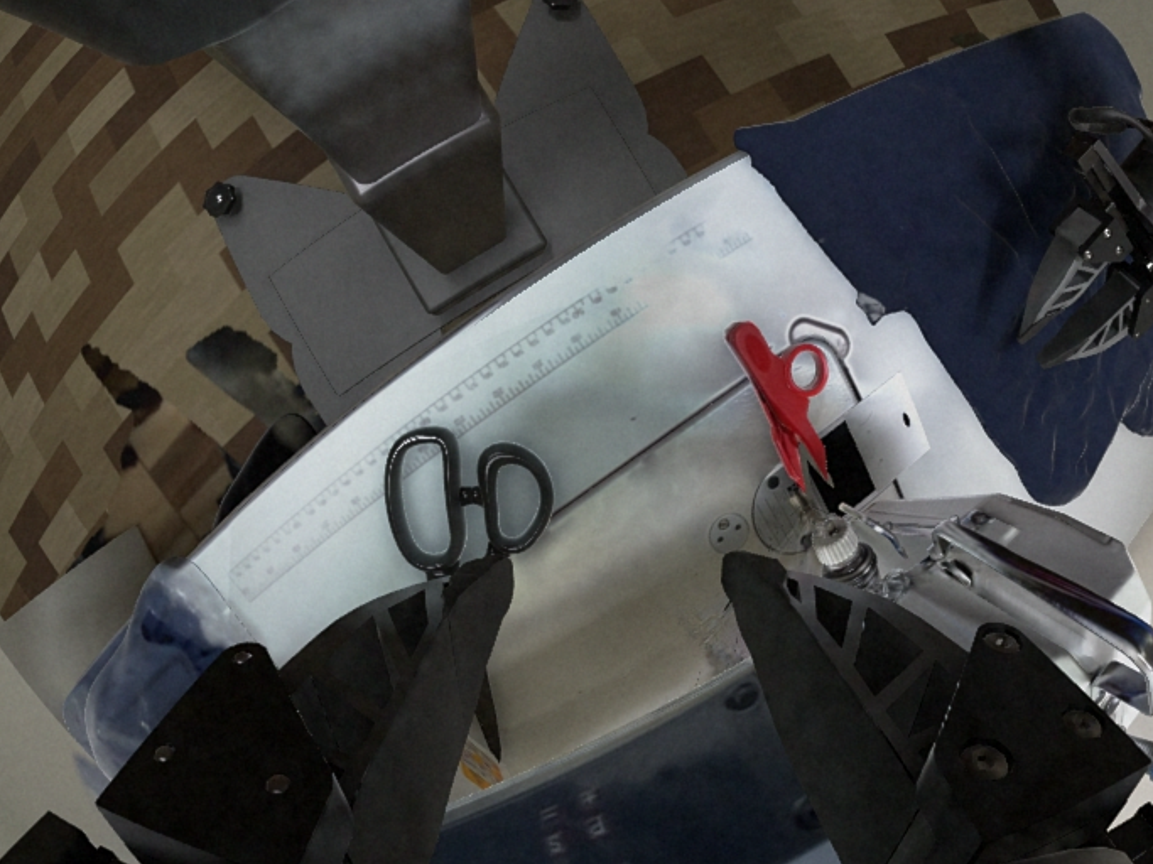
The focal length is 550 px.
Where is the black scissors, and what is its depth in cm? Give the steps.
Position in the image: (448, 562)
Edges: (388, 516), (545, 465)
Apparent size = sqrt((545 - 388)**2 + (516 - 465)**2) = 165 px
Real size ~ 8.7 cm
Depth = focal length * real size / apparent size = 550 * 8.7 / 165 = 29.0 cm
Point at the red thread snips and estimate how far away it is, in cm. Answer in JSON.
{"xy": [774, 370], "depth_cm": 29.4}
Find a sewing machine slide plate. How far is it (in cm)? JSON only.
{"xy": [873, 426], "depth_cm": 32.8}
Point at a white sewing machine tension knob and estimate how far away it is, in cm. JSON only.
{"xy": [828, 549], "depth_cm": 18.6}
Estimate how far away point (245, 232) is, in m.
0.761
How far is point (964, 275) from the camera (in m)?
0.298
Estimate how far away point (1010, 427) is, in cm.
33.8
